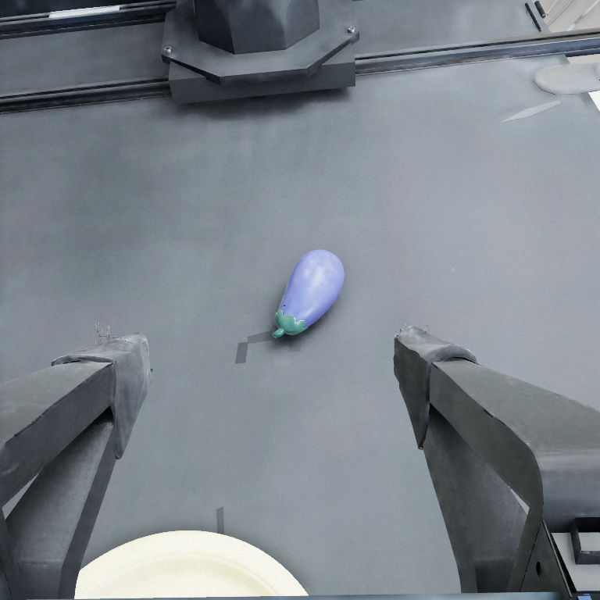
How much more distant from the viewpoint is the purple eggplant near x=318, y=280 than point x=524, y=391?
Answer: Approx. 35.4 centimeters.
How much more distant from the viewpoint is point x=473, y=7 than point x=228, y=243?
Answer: Approx. 22.2 centimeters.
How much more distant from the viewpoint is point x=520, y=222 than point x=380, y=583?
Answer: Approx. 17.4 centimeters.
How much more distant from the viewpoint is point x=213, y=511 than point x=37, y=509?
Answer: Approx. 28.1 centimeters.
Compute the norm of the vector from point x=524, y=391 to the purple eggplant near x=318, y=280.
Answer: Approx. 35.7 centimeters.
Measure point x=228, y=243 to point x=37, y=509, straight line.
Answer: Approx. 43.8 centimeters.
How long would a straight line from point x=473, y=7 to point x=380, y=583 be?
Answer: Approx. 66.9 centimeters.
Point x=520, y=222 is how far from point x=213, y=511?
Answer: Approx. 33.9 centimeters.
